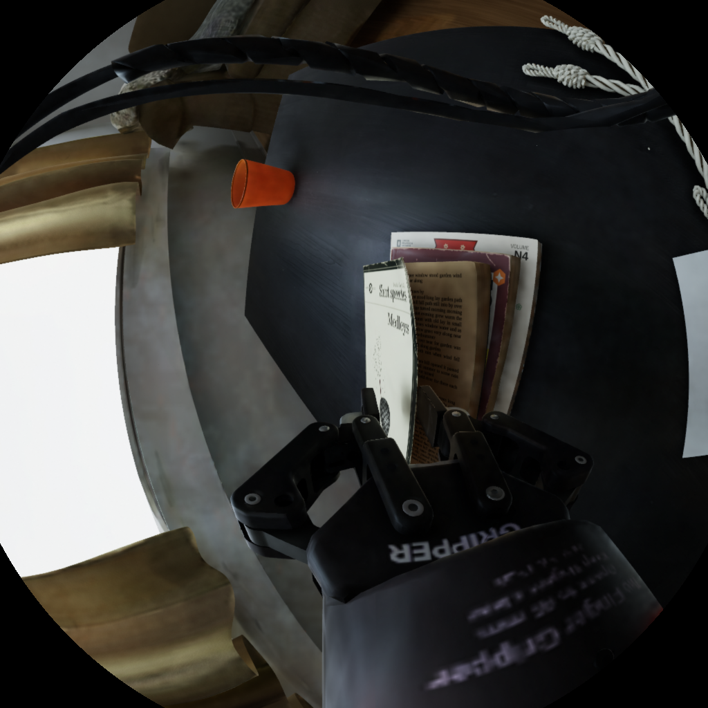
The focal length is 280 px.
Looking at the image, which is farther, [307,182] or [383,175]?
[307,182]

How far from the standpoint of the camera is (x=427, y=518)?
0.202 feet

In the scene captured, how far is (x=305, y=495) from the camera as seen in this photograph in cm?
9.8

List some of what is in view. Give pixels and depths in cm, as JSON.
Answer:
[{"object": "book", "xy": [498, 267], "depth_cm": 15.2}, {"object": "orange cup", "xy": [247, 174], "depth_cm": 29.8}]

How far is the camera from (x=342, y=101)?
249 millimetres

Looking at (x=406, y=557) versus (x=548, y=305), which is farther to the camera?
(x=548, y=305)

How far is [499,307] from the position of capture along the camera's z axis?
158 mm

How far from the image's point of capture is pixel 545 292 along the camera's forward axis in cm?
15.4

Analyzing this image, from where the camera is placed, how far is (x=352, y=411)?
352 mm

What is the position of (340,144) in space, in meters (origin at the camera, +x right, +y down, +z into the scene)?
(-0.017, -0.256, 0.272)

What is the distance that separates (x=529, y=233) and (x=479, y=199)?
0.157 feet

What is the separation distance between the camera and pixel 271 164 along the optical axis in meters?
0.412

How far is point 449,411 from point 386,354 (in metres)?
0.077

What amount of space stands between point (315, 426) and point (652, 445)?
0.717 feet

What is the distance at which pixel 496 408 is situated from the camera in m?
0.186

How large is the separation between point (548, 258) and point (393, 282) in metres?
0.110

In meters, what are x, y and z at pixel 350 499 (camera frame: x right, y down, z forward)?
(-0.001, 0.046, 0.079)

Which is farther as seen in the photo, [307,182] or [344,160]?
[307,182]
